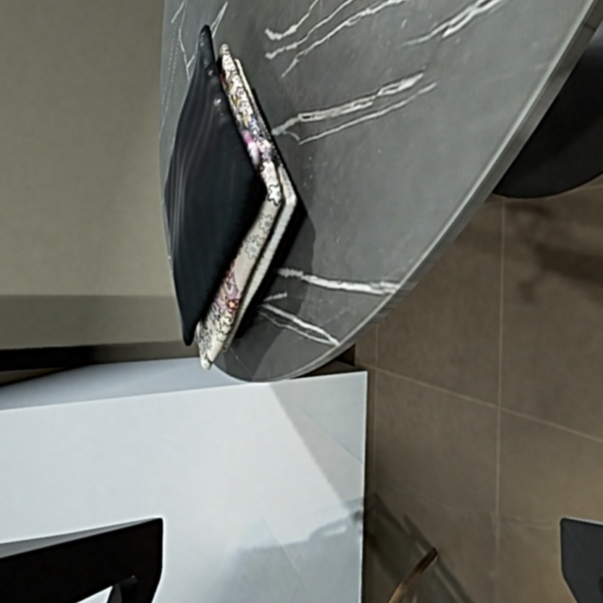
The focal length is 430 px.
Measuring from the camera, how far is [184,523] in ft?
4.411

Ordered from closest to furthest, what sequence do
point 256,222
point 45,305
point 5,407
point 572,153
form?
point 256,222
point 572,153
point 5,407
point 45,305

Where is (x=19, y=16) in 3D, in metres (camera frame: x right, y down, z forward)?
(-0.943, -0.958, 1.429)

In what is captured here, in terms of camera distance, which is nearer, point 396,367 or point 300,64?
point 300,64

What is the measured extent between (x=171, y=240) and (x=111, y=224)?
1.245 meters

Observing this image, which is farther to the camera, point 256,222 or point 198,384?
point 198,384

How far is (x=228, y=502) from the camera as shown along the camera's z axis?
4.606 feet

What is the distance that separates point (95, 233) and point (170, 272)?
302 millimetres

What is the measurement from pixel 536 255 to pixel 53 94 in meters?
1.631

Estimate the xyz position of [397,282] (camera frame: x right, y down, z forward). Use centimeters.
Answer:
(6.6, -1.3, 28.8)

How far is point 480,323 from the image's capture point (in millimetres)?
1150

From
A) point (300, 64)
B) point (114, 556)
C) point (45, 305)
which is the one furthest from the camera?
point (45, 305)

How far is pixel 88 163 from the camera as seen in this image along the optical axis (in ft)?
5.135

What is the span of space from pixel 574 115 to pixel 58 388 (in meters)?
1.523

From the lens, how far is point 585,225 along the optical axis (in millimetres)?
892

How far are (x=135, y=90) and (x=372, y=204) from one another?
1634 mm

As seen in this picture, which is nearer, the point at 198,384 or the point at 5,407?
the point at 5,407

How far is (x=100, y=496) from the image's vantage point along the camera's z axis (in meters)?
1.232

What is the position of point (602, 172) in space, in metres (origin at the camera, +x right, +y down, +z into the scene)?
(0.634, -0.271, 0.853)

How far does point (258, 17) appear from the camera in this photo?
51.6 cm

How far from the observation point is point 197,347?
1812 mm

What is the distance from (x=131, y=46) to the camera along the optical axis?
1586 mm

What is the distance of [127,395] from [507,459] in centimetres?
103.9
